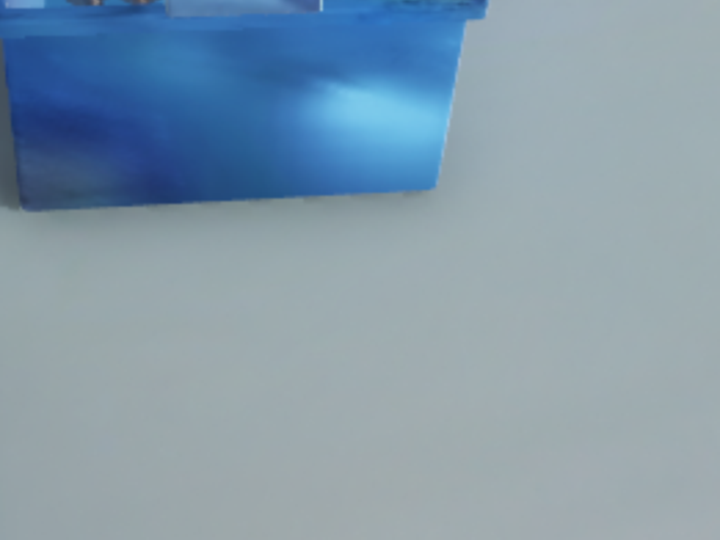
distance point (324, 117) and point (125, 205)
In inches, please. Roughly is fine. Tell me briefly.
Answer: Close to 2 in.
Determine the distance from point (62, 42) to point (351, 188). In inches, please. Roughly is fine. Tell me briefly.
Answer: 3 in or so.
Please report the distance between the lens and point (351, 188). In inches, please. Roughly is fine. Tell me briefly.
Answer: Somewhere near 17 in.
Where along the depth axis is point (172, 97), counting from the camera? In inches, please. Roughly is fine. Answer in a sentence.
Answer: The depth is 16 in.
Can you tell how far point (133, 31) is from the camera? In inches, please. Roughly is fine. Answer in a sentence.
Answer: It's 15 in away.
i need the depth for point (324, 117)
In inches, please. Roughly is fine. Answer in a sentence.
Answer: Its depth is about 16 in.
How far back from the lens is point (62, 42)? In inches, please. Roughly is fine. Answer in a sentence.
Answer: It's 15 in away.
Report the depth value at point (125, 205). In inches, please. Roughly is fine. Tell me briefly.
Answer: About 17 in.
